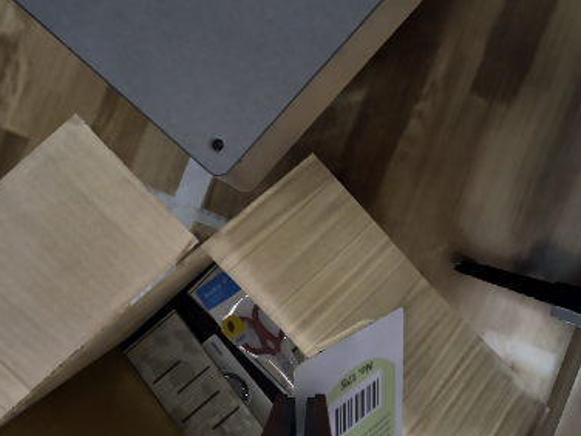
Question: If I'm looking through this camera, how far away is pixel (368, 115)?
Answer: About 774 mm.

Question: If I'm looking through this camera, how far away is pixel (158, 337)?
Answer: About 676 mm.

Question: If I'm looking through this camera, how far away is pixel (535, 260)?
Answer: About 767 mm.

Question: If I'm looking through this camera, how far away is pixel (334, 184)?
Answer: About 417 mm.

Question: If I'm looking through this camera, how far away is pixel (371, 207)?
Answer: About 773 mm.

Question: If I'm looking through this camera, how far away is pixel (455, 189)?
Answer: About 771 mm.

